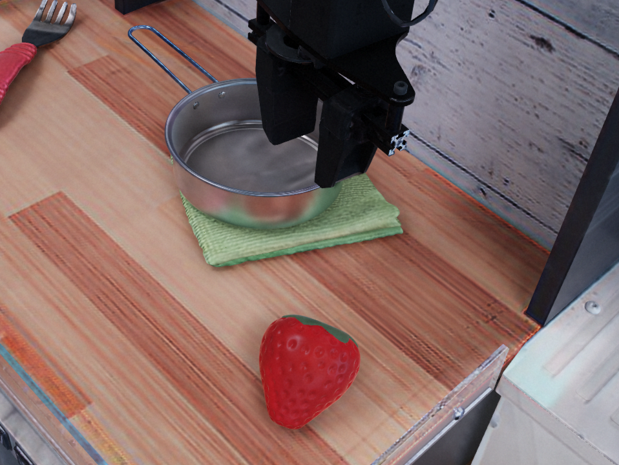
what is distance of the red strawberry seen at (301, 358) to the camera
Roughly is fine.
Approximately 34 cm.
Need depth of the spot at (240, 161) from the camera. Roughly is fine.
Approximately 47 cm.
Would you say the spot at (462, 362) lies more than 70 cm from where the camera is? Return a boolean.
False
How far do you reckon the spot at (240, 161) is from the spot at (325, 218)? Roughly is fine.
Approximately 6 cm.
